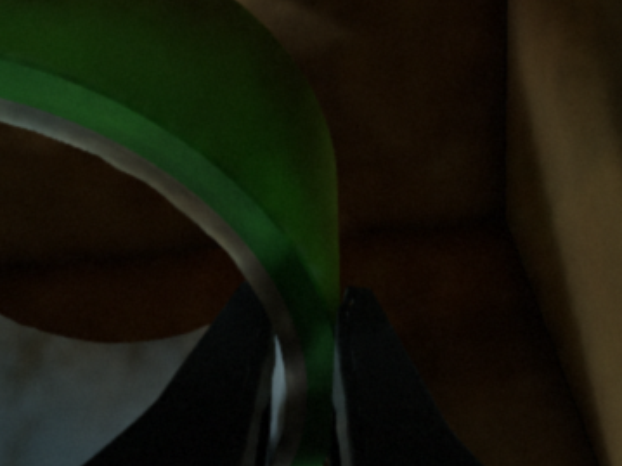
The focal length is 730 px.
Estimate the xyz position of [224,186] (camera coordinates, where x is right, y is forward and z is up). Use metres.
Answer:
(-0.009, 0.075, 0.005)

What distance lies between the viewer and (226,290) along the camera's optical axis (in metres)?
0.203

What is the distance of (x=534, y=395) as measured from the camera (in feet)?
0.526

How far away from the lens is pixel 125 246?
219 mm

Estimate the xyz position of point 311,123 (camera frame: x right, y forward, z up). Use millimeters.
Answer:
(0, 110, 17)

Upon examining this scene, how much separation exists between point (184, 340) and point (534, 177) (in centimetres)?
8.7

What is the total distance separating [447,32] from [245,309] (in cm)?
11.7

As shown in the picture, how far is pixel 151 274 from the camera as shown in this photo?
8.40 inches

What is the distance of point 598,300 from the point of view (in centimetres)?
13.0

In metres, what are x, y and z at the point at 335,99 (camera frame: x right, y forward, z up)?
(0.007, 0.190, 0.036)

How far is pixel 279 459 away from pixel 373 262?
0.111 m

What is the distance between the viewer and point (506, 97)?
0.618 ft

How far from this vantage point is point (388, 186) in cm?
20.6

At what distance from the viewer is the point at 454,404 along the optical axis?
0.529 feet

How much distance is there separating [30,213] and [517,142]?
13.9 cm

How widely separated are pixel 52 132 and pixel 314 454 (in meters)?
0.053

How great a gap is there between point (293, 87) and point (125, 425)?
6.9cm

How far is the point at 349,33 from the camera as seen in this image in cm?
18.0
